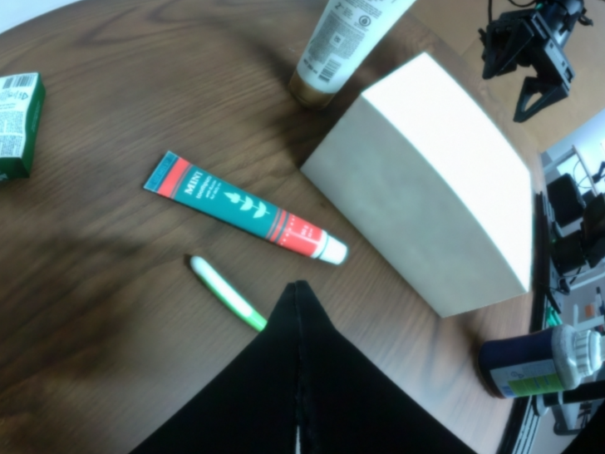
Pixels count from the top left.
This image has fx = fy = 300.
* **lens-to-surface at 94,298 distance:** 14 cm
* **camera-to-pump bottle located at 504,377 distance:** 22 cm
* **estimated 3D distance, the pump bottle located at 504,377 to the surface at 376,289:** 17 cm
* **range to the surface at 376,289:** 23 cm
